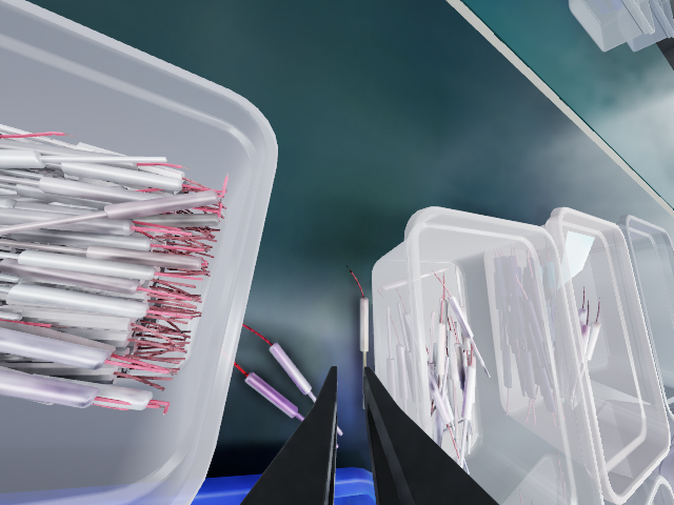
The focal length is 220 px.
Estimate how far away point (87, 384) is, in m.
0.078
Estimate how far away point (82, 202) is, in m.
0.083
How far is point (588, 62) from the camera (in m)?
0.463
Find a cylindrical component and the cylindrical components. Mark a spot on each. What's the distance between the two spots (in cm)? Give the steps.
Cylindrical component: pixel (363, 347), depth ≈ 15.2 cm
Cylindrical components: pixel (60, 323), depth ≈ 8.1 cm
Difference across the image ≈ 12.5 cm
Depth difference = 15.2 - 8.1 = 7.1 cm
Total distance = sqrt(difference across the image^2 + depth difference^2) = sqrt(12.5^2 + 7.1^2) = 14.4 cm
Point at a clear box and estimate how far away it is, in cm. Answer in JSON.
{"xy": [621, 425], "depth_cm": 19.6}
